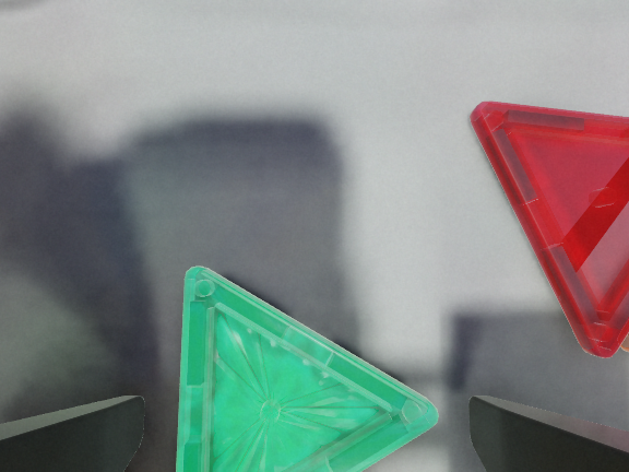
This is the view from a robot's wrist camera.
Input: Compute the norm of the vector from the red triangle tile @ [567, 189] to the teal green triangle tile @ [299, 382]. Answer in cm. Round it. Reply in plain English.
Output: The segment joining the red triangle tile @ [567, 189] and the teal green triangle tile @ [299, 382] has a length of 8 cm.
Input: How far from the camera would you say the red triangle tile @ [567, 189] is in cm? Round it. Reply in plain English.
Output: The depth of the red triangle tile @ [567, 189] is 8 cm.
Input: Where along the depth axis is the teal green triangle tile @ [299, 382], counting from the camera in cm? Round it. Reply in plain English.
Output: By my estimate, the teal green triangle tile @ [299, 382] is 8 cm from the camera.
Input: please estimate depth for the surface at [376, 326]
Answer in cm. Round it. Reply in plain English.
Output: In this image, the depth of the surface at [376, 326] is roughly 8 cm.
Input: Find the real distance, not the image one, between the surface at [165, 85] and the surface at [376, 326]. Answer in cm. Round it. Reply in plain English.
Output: The actual distance between the surface at [165, 85] and the surface at [376, 326] is close to 9 cm.
